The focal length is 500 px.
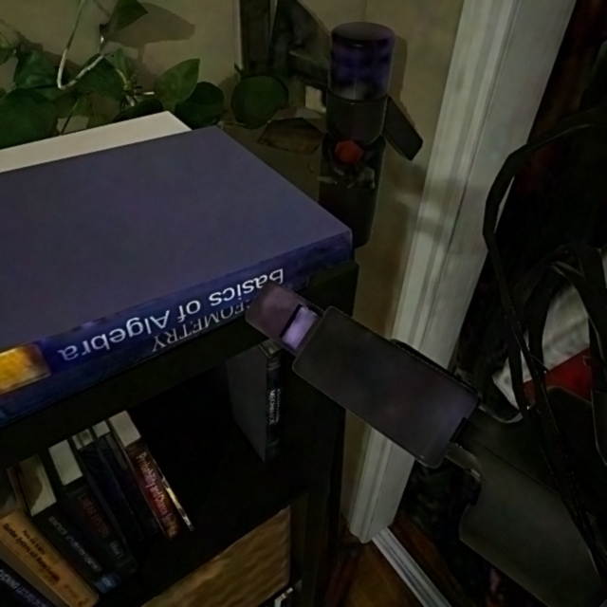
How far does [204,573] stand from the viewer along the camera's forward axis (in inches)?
25.82

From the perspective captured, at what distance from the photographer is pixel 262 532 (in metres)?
0.685

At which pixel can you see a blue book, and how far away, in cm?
[99,232], 28.7 cm

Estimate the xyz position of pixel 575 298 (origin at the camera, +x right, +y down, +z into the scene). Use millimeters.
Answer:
(473, -9, 869)

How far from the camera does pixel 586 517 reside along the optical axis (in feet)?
0.453

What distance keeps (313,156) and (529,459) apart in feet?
2.577

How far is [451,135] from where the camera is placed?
719 mm

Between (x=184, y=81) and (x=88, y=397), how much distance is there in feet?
1.150

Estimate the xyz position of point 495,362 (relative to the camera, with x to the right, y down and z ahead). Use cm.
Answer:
(46.9, 14.5, 121.9)

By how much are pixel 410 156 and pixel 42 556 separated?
70.0 cm

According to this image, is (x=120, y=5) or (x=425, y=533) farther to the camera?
(x=425, y=533)

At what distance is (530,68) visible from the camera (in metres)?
0.669

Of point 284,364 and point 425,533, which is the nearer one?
point 284,364

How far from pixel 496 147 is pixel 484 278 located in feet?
1.701

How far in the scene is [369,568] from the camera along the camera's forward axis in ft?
5.334

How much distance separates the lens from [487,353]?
4.073ft

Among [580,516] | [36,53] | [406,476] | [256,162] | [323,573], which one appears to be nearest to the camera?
[580,516]

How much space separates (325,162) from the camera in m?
0.722

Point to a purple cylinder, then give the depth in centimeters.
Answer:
[362,58], 59.8 centimeters
